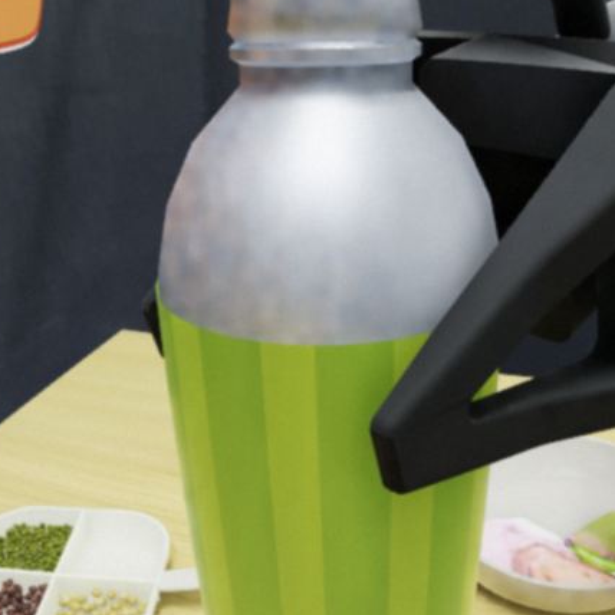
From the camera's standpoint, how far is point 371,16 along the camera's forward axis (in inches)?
4.08

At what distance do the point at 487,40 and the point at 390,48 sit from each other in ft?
0.216

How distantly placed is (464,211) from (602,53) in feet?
0.209

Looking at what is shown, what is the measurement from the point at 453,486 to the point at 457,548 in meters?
0.016

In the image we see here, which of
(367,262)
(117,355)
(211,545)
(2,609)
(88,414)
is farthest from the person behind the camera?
(117,355)

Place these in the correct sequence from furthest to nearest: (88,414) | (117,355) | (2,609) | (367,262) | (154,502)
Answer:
(117,355) > (88,414) > (154,502) > (2,609) > (367,262)

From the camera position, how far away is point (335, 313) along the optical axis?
0.105 metres

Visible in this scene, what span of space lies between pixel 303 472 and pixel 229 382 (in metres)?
0.018

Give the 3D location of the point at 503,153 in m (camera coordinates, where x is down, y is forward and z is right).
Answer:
(-0.039, 0.183, 0.049)

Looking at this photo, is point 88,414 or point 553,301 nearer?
point 553,301

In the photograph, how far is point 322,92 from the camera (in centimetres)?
10.8

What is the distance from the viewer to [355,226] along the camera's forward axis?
103 millimetres

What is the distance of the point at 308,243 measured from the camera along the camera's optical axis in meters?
0.103

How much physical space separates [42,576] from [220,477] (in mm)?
432

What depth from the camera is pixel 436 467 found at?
0.361ft

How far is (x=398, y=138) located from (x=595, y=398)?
58mm

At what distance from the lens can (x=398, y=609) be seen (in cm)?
12.8

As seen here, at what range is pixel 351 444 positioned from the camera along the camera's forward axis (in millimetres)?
112

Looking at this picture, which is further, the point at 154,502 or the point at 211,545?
the point at 154,502

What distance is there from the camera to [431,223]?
0.107 meters

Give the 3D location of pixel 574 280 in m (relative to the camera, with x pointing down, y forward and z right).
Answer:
(-0.004, 0.111, 0.041)

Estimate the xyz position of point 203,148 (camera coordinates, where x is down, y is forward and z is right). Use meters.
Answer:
(-0.025, 0.115, -0.016)
